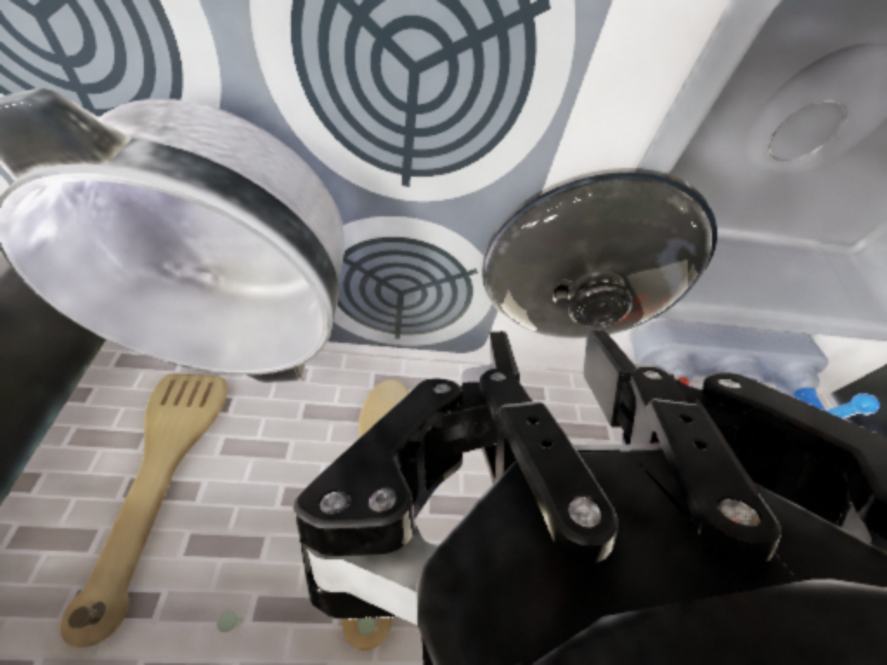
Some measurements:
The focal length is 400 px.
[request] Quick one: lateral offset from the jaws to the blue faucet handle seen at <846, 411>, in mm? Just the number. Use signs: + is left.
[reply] -200
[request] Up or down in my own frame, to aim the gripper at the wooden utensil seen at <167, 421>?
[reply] down
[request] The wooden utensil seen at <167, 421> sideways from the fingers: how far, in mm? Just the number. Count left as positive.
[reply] 221
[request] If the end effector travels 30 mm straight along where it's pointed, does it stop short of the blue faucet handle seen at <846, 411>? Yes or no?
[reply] Yes.
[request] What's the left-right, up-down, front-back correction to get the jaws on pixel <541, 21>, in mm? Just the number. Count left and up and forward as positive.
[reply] [9, 118, 18]
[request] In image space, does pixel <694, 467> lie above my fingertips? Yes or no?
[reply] No.
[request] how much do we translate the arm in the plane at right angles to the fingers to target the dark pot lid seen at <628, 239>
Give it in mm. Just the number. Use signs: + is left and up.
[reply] [-43, 40]
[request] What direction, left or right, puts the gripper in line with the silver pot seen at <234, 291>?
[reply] left
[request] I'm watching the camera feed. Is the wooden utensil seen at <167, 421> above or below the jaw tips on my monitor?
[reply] Below.
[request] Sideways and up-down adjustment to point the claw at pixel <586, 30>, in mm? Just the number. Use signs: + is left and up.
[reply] [-8, 116]
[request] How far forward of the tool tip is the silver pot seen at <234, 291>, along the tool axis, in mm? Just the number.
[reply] 78
